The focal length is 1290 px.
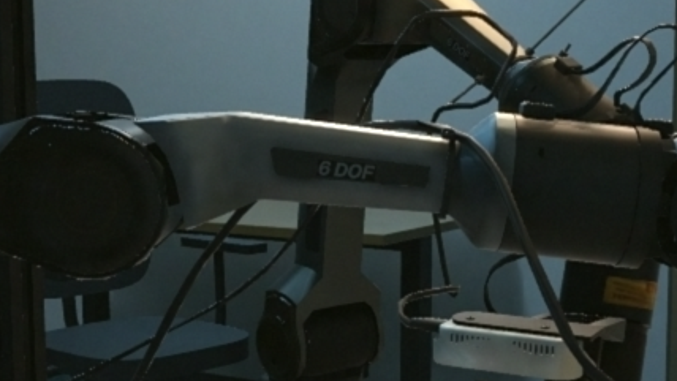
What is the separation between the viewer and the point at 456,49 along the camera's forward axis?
89.5 centimetres

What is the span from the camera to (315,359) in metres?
1.035

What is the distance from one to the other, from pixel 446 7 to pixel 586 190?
41.1 centimetres

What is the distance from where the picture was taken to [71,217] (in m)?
0.501

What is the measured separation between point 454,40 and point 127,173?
0.438 m

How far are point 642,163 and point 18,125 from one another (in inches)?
9.73

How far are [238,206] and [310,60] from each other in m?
0.472

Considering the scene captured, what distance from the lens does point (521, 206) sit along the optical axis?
515mm

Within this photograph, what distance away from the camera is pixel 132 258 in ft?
1.652

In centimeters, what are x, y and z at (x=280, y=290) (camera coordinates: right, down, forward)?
(-4.7, 8.0, 103.7)

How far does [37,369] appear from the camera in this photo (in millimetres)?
837

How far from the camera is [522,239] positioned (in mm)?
472

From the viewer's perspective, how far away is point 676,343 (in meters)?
1.509

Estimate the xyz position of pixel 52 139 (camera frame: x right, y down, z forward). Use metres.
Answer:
(-0.111, -0.020, 0.499)

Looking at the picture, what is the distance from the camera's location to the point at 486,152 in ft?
1.675

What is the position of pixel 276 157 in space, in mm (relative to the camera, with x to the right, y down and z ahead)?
(-25, -13, 522)
